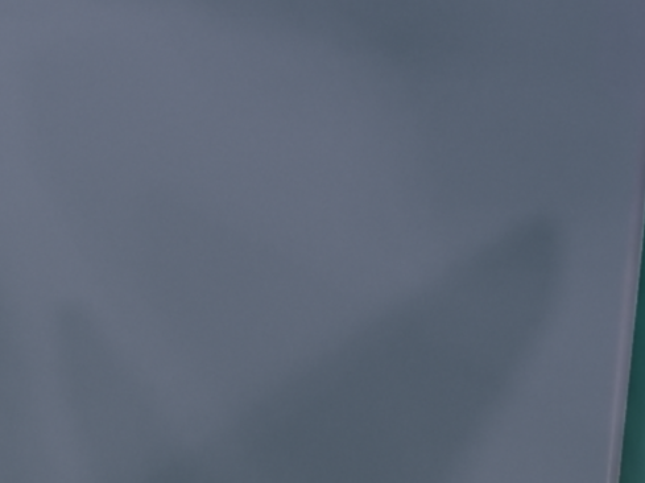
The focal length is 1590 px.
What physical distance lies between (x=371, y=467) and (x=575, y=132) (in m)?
0.048

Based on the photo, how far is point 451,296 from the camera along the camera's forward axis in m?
0.181

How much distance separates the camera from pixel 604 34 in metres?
0.167

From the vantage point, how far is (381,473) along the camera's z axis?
19.1cm

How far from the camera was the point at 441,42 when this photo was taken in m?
0.168

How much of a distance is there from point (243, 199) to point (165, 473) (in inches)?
1.46

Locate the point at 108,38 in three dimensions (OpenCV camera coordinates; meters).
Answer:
(-0.023, -0.021, 0.168)

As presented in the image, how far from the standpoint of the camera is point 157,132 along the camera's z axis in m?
0.172

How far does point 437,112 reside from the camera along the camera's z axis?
17.1 cm

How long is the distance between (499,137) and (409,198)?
12mm

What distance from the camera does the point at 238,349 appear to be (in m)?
0.184

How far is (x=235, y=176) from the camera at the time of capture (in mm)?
174

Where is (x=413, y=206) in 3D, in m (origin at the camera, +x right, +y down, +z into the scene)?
(0.010, -0.004, 0.176)

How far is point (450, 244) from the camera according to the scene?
0.583 feet

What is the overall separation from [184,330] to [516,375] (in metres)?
0.039

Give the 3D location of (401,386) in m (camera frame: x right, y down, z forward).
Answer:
(0.009, 0.017, 0.186)
